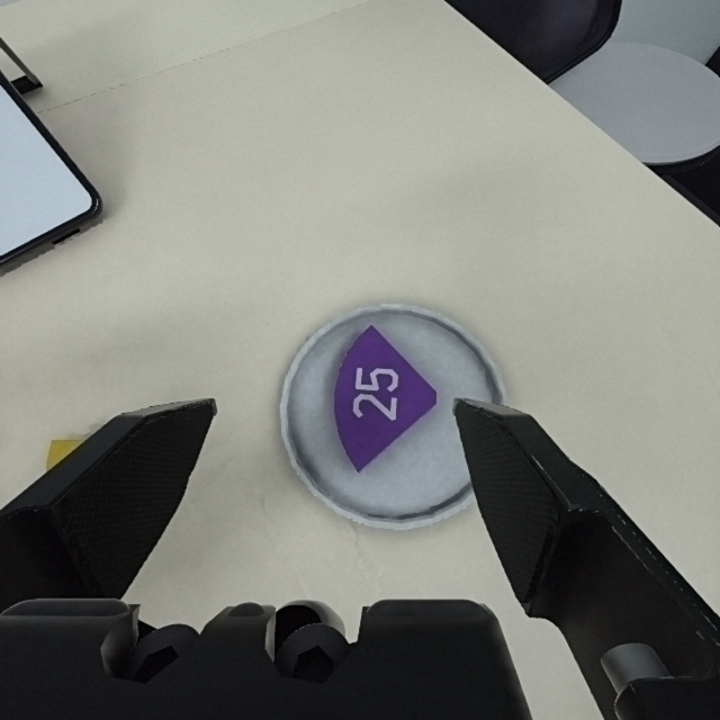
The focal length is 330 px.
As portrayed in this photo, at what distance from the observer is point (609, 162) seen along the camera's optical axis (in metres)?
0.232

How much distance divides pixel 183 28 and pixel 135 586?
0.476m

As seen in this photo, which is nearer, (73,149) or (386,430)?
(386,430)

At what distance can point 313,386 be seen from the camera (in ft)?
0.587

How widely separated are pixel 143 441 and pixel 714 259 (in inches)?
11.97

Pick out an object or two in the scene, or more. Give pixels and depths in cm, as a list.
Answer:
- purple slice (363, 398): 15.9 cm

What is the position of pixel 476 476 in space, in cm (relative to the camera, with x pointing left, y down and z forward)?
(-3.0, 3.0, 8.4)

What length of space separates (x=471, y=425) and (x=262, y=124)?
0.298 meters

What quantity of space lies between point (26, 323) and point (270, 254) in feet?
0.527

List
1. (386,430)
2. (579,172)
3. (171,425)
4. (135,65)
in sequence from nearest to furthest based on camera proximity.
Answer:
(171,425) < (386,430) < (579,172) < (135,65)

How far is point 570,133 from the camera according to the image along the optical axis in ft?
0.804

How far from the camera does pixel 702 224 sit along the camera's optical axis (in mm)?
209

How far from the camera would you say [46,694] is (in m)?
0.018

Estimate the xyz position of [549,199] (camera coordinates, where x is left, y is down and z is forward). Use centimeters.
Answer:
(-13.0, -11.0, 22.3)

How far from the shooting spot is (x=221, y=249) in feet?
0.729

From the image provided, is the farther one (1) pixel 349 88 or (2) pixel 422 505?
(1) pixel 349 88

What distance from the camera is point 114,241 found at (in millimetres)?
230

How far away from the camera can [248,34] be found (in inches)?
12.46
